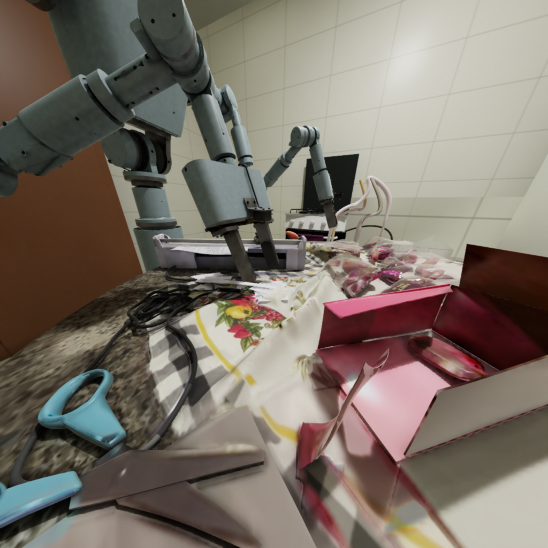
Estimate depth: the wrapped candy bar at pixel 465,362.
(A) 6.3 inches (B) 3.6 inches
=> (A) 6.3 inches
Ranking the coiled black cord at pixel 143,301 and the open pink box at pixel 393,381 by distance from the camera, which comes out farther?
(A) the open pink box (B) the coiled black cord
=> (B) the coiled black cord
distance from camera to the point at 489,361?
(A) 21.1 inches (B) 10.1 inches (C) 7.0 inches (D) 14.6 inches
=> (C) 7.0 inches
What's the distance between the wrapped candy bar at pixel 465,362 and the blue handled scissors at pixel 118,480?
(A) 49.5 inches (B) 23.9 inches (C) 11.5 inches
=> (C) 11.5 inches
What's the distance from my viewpoint to the point at 147,492?
(A) 31.3 inches (B) 15.3 inches (C) 3.7 inches (D) 7.5 inches
=> (C) 3.7 inches
what depth is the point at 2,479 at
(A) 1.0 inches (B) 4.0 inches (C) 2.0 inches (D) 0.5 inches
=> (B) 4.0 inches
Measure the straight-line distance from the open pink box at pixel 393,381 to the coiled black cord at pixel 143,301.
(A) 23.7 inches (B) 42.9 inches (C) 13.0 inches (D) 7.2 inches
=> (C) 13.0 inches
